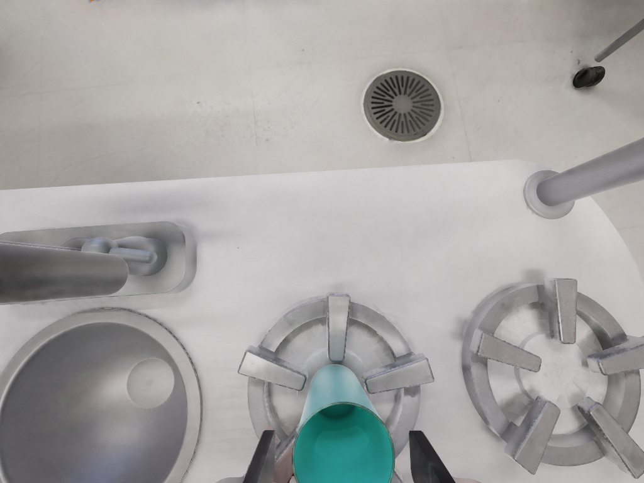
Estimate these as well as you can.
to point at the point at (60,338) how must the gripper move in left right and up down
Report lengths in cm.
22.5 cm left and 3.8 cm up.

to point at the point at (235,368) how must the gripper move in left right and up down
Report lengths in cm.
8.0 cm left and 1.5 cm up.

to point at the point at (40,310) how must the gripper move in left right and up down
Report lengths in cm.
24.1 cm left and 6.0 cm up.

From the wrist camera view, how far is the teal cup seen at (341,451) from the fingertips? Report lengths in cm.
2.5 cm.

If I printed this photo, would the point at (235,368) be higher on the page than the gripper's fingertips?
Yes.

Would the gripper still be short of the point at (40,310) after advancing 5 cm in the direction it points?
Yes.

